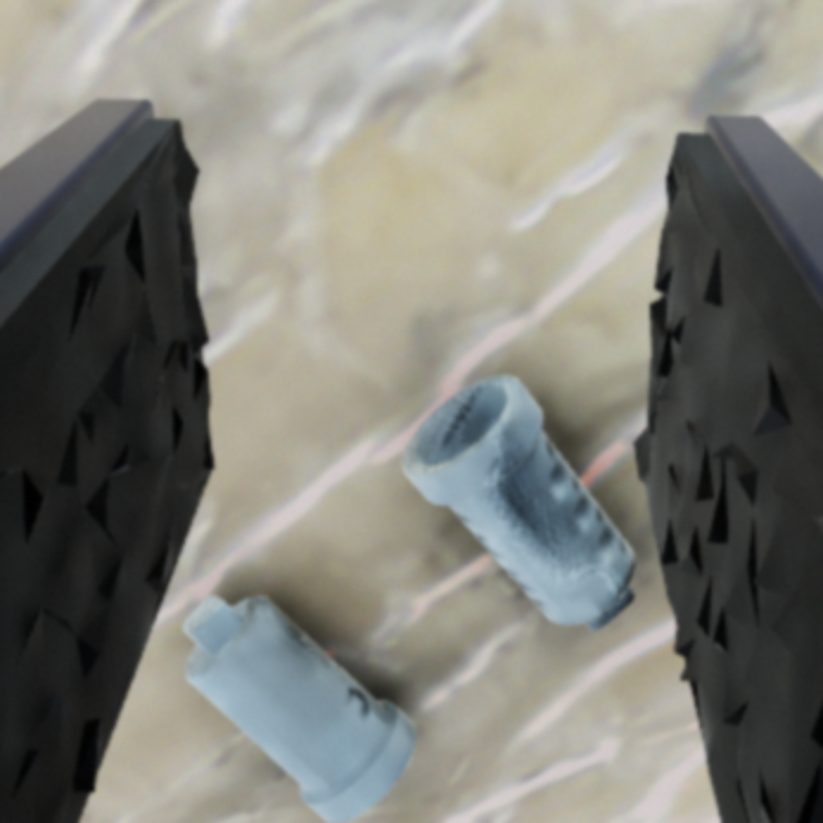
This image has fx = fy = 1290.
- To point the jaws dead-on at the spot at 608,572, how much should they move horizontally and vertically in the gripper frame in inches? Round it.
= right by 1, then down by 2
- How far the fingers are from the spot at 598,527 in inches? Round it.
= 3
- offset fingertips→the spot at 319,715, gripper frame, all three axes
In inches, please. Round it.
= left by 1, then down by 3, then forward by 2
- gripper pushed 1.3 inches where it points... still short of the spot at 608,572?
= Yep
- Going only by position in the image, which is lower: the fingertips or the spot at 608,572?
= The spot at 608,572
